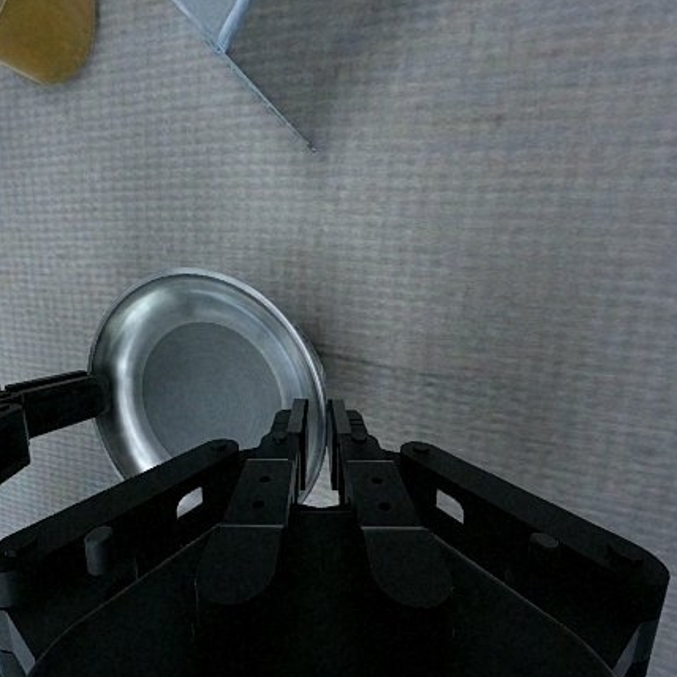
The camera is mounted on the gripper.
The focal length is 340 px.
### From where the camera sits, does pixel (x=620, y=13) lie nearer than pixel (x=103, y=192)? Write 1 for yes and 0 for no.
1

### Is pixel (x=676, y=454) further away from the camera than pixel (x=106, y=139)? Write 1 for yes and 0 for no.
0

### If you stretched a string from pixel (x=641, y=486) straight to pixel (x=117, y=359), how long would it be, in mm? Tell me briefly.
Looks like 325 mm.

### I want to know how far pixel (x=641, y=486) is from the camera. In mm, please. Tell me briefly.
227 mm or so.

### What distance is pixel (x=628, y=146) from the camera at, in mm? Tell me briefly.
Looks like 200 mm.

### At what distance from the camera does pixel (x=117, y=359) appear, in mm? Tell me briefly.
Close to 180 mm.

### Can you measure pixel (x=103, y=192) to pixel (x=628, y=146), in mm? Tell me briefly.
359 mm

